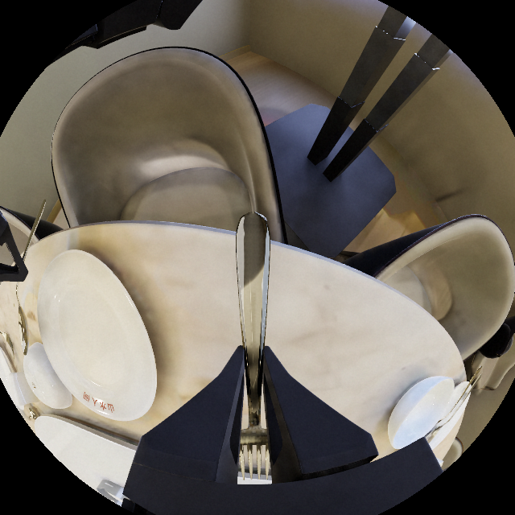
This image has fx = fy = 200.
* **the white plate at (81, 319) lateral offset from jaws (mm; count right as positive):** -196
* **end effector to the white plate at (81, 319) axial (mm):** 48
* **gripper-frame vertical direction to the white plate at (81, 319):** down
